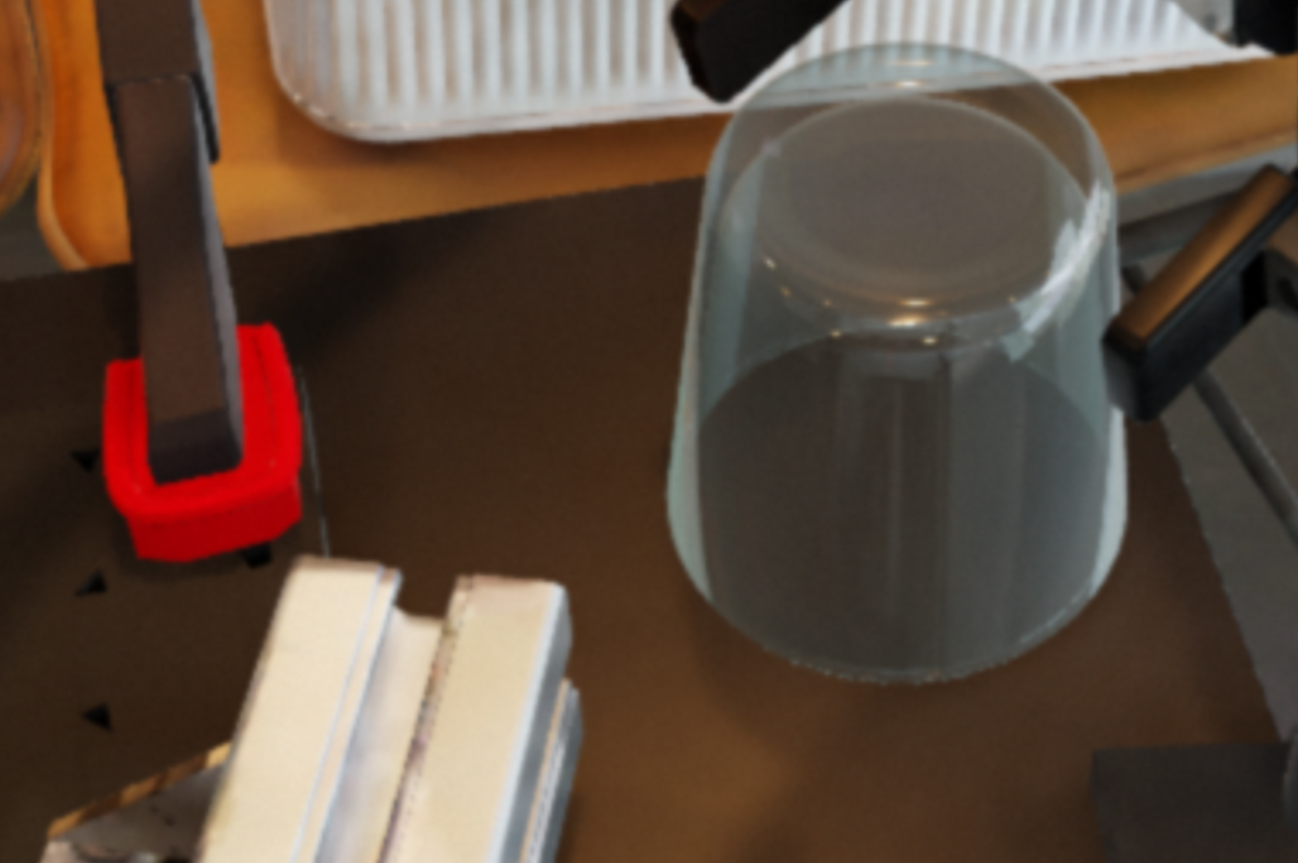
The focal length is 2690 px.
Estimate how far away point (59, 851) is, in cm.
38.5
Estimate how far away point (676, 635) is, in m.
0.431
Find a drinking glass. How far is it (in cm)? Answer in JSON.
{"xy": [940, 347], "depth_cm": 37.9}
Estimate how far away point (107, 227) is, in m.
0.595
